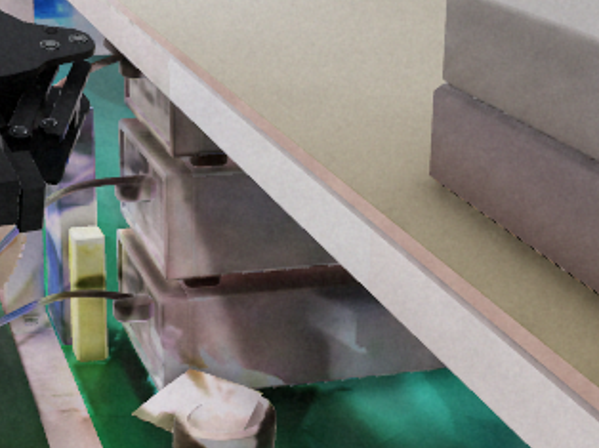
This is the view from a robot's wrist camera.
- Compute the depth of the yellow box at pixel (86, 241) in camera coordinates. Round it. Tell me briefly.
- Looks like 1.3 m.
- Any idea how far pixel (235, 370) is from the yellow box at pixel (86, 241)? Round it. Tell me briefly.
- I get 0.2 m.
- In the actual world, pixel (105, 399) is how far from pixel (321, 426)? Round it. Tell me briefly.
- ~0.2 m
